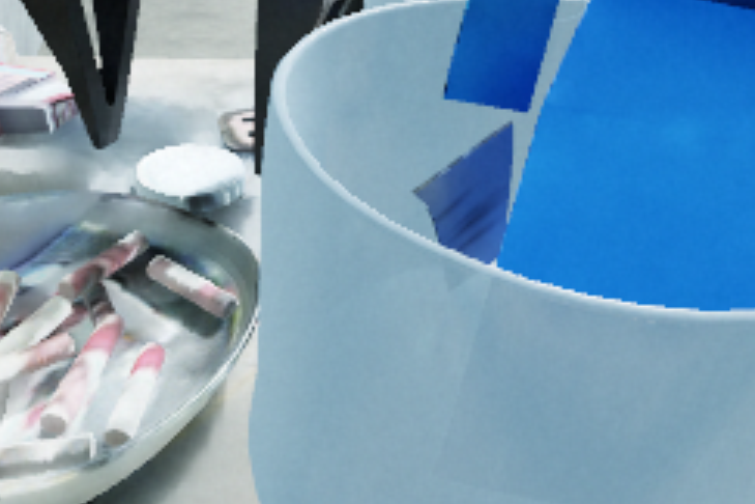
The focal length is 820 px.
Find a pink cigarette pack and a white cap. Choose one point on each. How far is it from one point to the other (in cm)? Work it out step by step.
Pink cigarette pack: pixel (4, 98), depth ≈ 32.0 cm
White cap: pixel (209, 188), depth ≈ 29.6 cm
Offset in the image plane ≈ 9.3 cm
Depth offset = 32.0 - 29.6 = 2.4 cm
Distance = √(offset in the image plane² + depth offset²) = √(9.3² + 2.4²) = 9.6 cm
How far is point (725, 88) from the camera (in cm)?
13.8
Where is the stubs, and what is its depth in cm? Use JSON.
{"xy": [26, 337], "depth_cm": 21.0}
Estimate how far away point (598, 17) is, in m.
0.148
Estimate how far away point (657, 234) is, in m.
0.148
